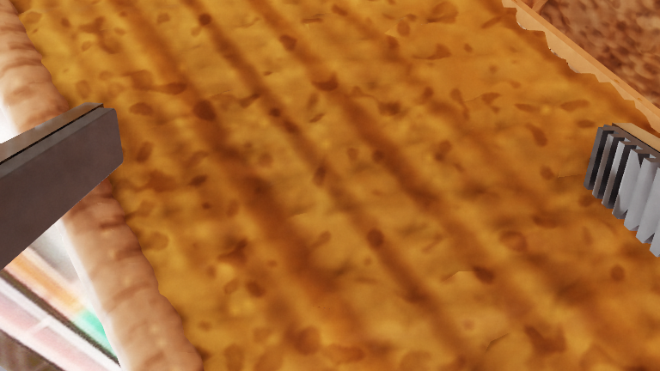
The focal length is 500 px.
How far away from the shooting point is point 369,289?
94mm

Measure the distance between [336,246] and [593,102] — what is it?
67 millimetres

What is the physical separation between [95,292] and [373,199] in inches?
2.19

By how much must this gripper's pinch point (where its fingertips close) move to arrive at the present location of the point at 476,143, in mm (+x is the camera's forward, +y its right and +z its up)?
(8, 27, 1)

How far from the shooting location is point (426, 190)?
0.104m

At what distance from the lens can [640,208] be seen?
0.261ft

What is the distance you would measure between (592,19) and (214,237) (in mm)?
252

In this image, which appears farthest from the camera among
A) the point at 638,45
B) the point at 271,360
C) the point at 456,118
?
the point at 638,45

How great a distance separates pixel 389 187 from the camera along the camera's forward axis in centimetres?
10.4

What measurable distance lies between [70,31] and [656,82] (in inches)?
10.56

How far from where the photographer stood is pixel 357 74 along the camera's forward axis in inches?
4.58

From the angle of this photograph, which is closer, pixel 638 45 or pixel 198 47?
pixel 198 47

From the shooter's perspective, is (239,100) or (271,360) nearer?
(271,360)

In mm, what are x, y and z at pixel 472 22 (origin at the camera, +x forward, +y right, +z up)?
(123, 35, 40)

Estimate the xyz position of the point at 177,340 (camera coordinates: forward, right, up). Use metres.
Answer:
(0.089, -0.027, -0.027)

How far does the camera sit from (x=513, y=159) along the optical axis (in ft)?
0.346

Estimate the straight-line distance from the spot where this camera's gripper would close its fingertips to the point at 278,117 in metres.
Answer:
0.022

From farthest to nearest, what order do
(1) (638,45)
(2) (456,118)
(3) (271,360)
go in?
1. (1) (638,45)
2. (2) (456,118)
3. (3) (271,360)

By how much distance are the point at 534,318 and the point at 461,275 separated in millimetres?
15

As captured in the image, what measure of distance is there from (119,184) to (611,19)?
256mm

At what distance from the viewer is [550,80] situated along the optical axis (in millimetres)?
115

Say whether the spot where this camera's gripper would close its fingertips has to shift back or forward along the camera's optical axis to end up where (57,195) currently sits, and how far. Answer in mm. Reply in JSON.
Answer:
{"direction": "back", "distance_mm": 20}

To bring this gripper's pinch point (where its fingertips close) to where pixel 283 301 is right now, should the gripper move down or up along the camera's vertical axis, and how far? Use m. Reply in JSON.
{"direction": "down", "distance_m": 0.030}

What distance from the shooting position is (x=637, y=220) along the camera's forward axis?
0.080 metres

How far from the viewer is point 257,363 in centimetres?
8.8

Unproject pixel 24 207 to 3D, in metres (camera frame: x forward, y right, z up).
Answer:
(0.070, -0.043, -0.003)
